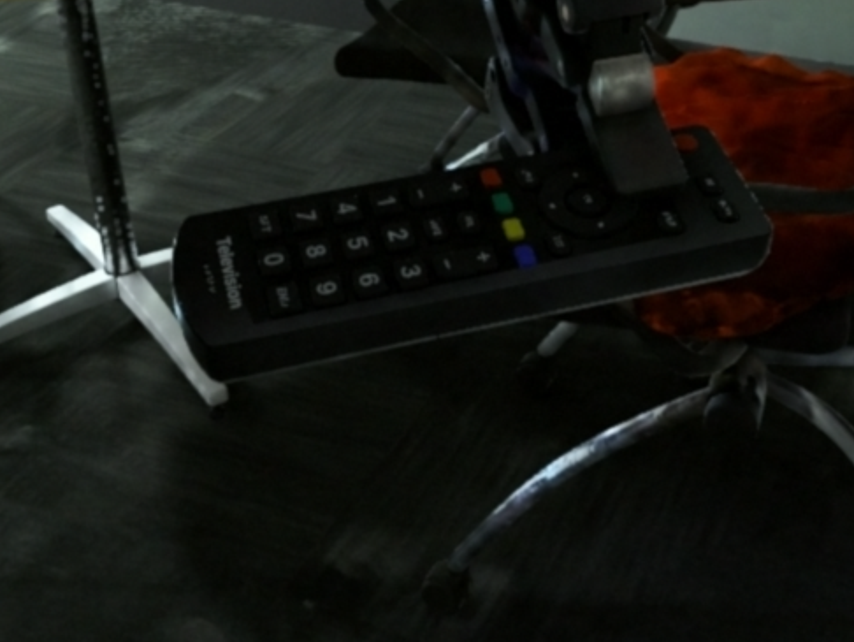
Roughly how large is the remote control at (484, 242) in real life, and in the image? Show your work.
Real size ≈ 16.0 cm
Edges: (175, 304), (750, 190)
Size in pixels = sqrt((750 - 175)^2 + (304 - 190)^2) = 586 px
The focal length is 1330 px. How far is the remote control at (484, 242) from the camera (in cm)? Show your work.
Depth = focal length * real size / size in pixels = 1330 * 16.0 / 586 = 36.3 cm
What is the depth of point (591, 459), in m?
1.399
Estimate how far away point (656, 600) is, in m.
1.577
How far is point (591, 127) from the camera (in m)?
0.380
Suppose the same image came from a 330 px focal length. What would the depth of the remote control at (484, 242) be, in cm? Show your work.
Depth = focal length * real size / size in pixels = 330 * 16.0 / 586 = 9.0 cm
